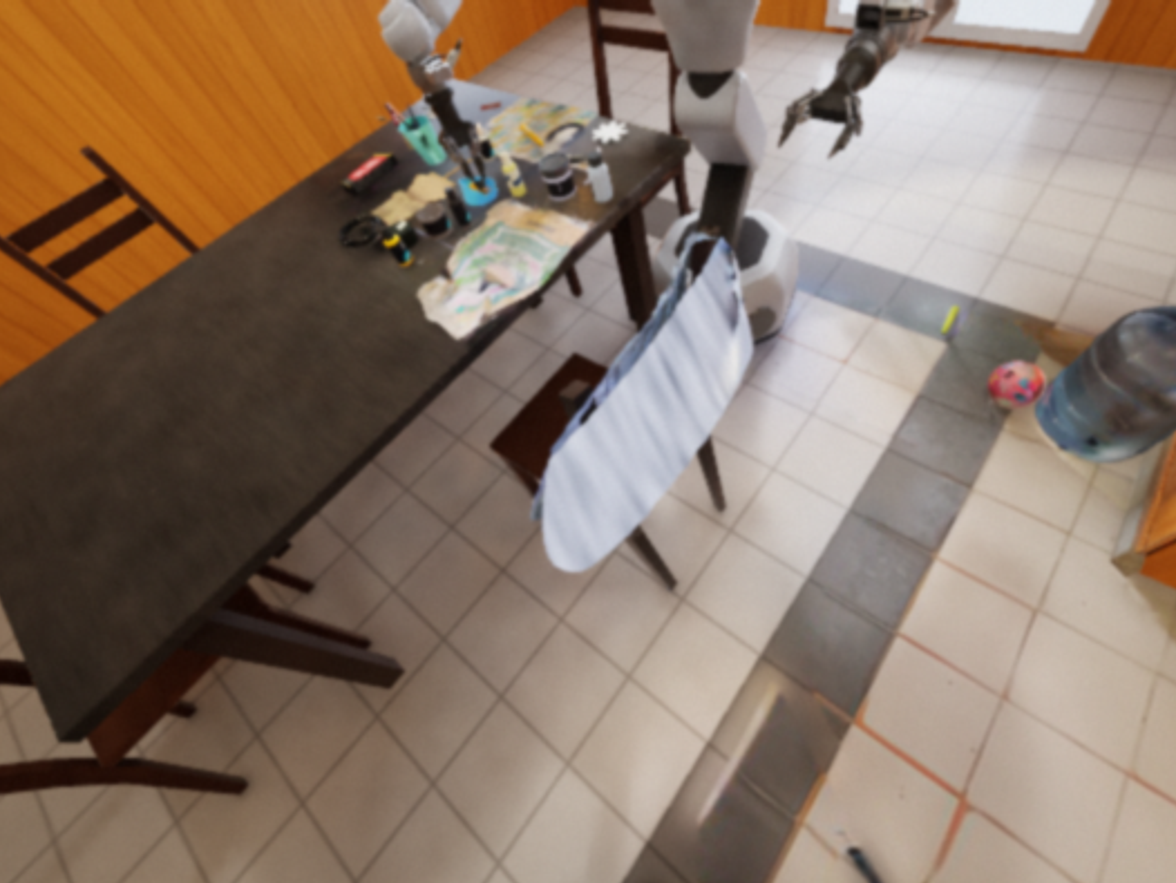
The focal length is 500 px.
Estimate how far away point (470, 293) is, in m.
1.055
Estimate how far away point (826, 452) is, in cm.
165.6
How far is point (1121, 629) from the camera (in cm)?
127.9
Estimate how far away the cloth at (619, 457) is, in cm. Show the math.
True size ≈ 55.4 cm
Edges: (552, 563), (739, 271)
Size in pixels = √((739 - 552)² + (563 - 271)²) = 347 px
Distance from the camera = focal length × true size / size in pixels = 500 × 55.4 / 347 = 79.8 cm
